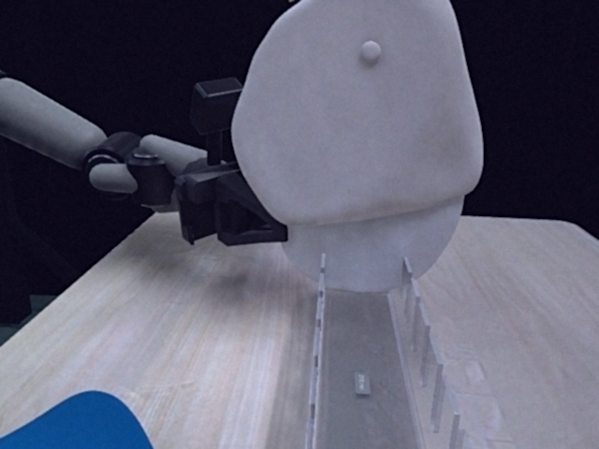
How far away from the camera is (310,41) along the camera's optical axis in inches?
14.40

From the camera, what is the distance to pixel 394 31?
36.2cm

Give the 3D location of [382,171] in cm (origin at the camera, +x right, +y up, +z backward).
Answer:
(6.1, 3.9, -36.8)

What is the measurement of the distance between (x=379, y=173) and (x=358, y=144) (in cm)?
2.6

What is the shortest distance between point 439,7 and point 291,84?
12.0 centimetres

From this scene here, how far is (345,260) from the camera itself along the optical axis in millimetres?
401

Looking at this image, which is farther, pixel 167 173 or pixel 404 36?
pixel 167 173

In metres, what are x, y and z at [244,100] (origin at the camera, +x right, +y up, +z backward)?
(-0.041, 0.092, -0.373)

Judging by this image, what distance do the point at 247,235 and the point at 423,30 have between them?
216 mm

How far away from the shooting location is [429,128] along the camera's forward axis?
367 millimetres

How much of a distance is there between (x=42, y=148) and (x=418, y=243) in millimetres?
413

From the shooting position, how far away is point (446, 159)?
380 mm

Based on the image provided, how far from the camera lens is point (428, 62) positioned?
36.2 cm

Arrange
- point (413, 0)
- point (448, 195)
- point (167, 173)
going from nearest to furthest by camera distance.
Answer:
1. point (413, 0)
2. point (448, 195)
3. point (167, 173)

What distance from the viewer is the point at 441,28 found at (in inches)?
14.24

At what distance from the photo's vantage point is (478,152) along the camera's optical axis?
40.1 cm

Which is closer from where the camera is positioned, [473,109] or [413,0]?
[413,0]
